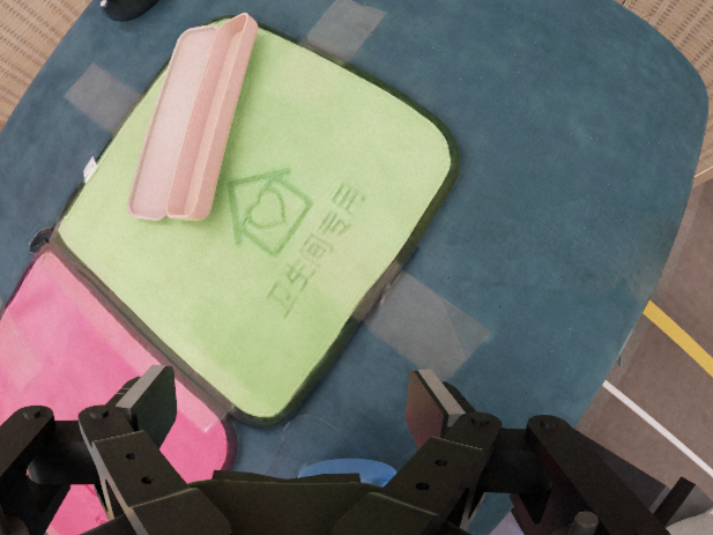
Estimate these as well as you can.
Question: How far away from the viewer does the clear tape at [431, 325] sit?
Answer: 31.0 cm

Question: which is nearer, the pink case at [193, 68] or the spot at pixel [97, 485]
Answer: The spot at pixel [97, 485]

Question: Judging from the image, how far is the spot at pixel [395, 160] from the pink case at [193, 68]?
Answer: 21.3 cm

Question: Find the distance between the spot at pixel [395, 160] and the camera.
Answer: 32.3 cm

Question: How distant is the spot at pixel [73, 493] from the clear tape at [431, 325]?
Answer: 38.7 cm

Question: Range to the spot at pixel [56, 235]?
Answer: 34.7 cm

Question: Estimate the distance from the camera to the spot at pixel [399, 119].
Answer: 32.7 cm

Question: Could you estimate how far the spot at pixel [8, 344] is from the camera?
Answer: 33.7 cm

